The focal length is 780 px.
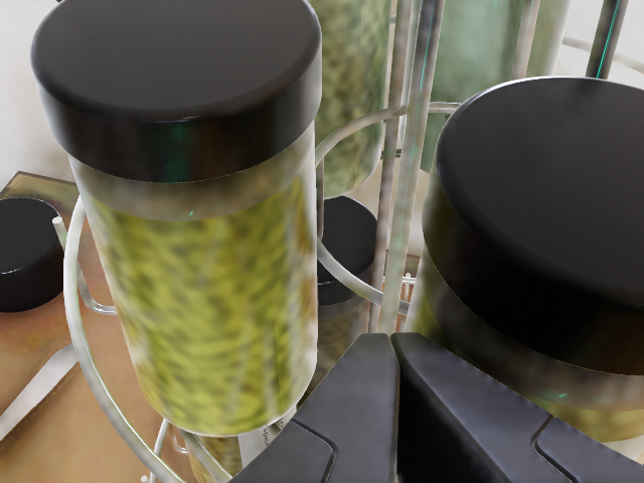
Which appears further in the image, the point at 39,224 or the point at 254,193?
the point at 39,224

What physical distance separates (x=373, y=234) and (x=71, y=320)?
129mm

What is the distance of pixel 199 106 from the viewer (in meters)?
0.106

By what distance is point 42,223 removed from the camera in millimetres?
377

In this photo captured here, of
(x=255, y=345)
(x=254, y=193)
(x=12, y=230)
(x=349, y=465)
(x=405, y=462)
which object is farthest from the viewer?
(x=12, y=230)

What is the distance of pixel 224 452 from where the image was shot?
262mm

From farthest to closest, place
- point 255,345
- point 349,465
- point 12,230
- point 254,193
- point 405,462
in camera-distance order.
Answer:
point 12,230 → point 255,345 → point 254,193 → point 405,462 → point 349,465

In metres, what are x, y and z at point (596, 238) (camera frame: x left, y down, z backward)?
(-0.031, 0.000, -0.086)

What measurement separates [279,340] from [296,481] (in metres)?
0.089

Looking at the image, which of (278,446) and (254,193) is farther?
(254,193)

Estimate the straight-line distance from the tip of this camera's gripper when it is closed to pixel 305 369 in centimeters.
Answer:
6.0

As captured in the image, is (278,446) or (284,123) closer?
(278,446)

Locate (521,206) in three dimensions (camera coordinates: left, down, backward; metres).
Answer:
(-0.023, -0.004, -0.089)

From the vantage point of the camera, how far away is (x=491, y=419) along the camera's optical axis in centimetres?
7.6

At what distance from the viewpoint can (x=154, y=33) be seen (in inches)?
4.67

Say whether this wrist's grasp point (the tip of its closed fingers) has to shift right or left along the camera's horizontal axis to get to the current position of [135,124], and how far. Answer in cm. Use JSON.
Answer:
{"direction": "left", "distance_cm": 3.5}

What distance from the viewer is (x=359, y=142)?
0.696 ft

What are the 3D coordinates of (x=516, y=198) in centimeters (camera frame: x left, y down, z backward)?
(-2.3, -0.5, -9.0)

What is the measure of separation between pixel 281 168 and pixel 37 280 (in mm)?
278

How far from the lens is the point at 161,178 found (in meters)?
0.112

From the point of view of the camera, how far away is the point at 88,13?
12.3cm

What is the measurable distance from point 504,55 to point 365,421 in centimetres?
14.2

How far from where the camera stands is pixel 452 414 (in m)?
0.078

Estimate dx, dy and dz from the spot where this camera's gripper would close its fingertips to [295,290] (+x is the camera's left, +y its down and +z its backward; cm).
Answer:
(1.4, -0.9, -3.5)

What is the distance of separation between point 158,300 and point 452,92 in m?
0.107

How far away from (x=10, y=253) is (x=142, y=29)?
0.274 m

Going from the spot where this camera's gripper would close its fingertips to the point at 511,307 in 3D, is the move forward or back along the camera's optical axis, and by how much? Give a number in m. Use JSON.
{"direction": "back", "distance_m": 0.024}
